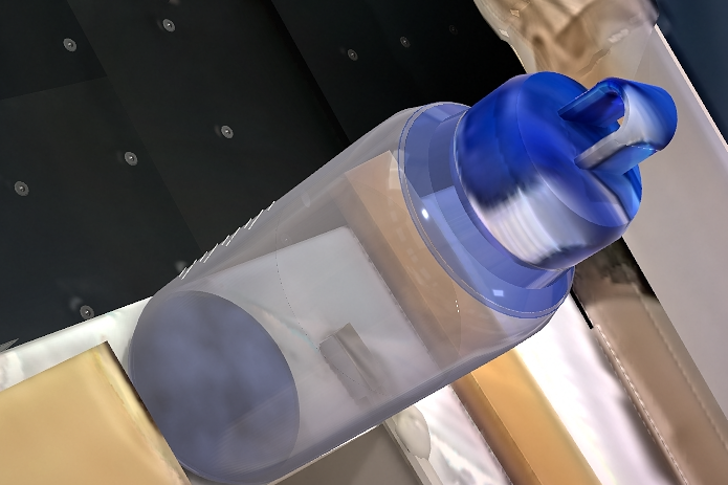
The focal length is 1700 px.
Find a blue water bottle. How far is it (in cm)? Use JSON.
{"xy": [403, 248], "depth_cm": 61.7}
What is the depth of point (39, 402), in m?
0.69
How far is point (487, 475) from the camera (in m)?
0.87
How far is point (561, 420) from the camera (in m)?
0.93
